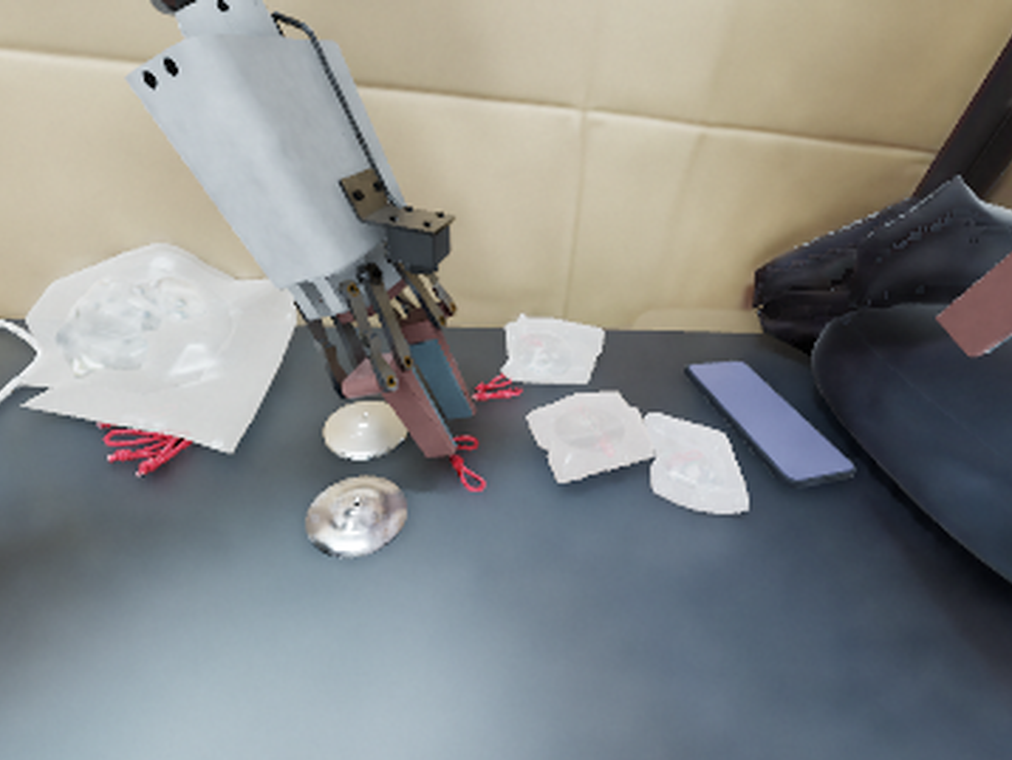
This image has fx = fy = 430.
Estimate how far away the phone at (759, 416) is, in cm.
36.9
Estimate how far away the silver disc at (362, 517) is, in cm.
22.8
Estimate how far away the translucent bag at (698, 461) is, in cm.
28.7
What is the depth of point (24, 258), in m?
0.31
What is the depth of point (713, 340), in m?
0.47
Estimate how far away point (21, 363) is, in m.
0.30
